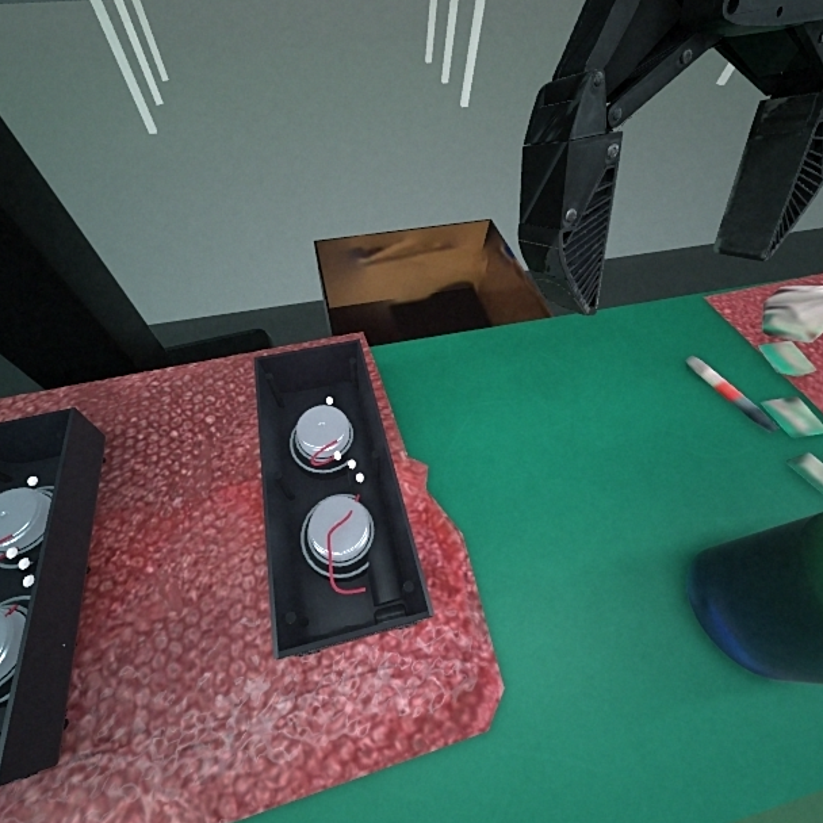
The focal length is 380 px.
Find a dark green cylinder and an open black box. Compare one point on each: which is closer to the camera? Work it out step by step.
Dark green cylinder: at (818, 569), depth ≈ 20.3 cm
Open black box: at (329, 506), depth ≈ 27.5 cm
Compare the depths: 20.3 < 27.5
Answer: dark green cylinder
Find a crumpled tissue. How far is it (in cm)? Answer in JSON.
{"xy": [781, 313], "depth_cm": 41.4}
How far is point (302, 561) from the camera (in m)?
0.289
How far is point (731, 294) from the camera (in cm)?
46.6
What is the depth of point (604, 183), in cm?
14.7
